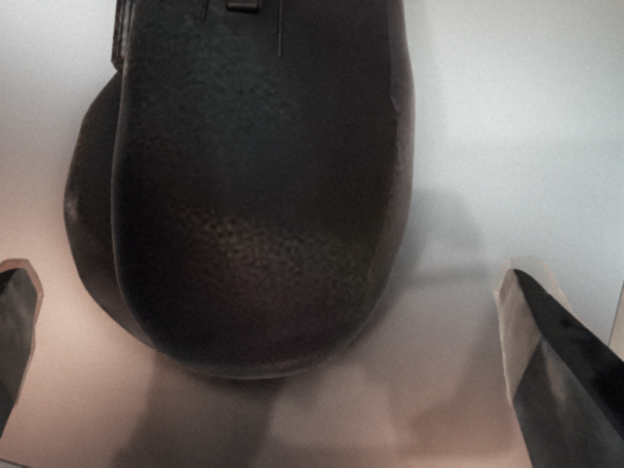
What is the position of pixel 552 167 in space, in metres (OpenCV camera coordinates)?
(0.063, -0.018, 0.146)

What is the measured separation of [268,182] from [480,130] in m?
0.074

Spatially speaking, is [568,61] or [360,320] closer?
[360,320]

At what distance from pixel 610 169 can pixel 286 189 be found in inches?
3.80

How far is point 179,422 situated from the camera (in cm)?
14.1

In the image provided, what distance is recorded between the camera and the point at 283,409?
5.56 inches

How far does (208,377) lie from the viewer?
0.464 feet

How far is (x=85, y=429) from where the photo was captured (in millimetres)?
140

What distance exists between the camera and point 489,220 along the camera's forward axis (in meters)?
0.145

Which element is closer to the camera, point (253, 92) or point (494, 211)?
point (253, 92)

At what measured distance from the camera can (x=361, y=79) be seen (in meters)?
0.106

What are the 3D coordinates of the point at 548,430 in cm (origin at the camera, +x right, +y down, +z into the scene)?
(3.7, 3.1, 8.7)

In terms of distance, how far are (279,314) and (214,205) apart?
0.087 feet

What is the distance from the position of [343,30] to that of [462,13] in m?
0.057

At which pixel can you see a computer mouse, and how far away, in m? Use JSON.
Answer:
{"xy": [244, 137], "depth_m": 0.095}

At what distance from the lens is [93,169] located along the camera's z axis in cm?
13.7

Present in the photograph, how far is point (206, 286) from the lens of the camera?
102mm

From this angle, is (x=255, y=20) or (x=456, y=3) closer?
(x=255, y=20)
